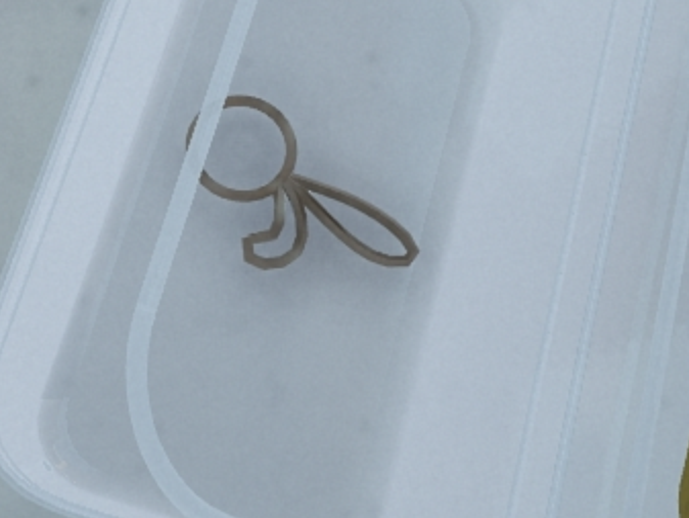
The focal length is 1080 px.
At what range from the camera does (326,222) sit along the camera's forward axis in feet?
0.624

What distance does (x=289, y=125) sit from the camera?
193mm

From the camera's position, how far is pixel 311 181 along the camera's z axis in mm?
191

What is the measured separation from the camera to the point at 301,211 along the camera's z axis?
189 mm

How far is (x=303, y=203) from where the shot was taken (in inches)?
7.51
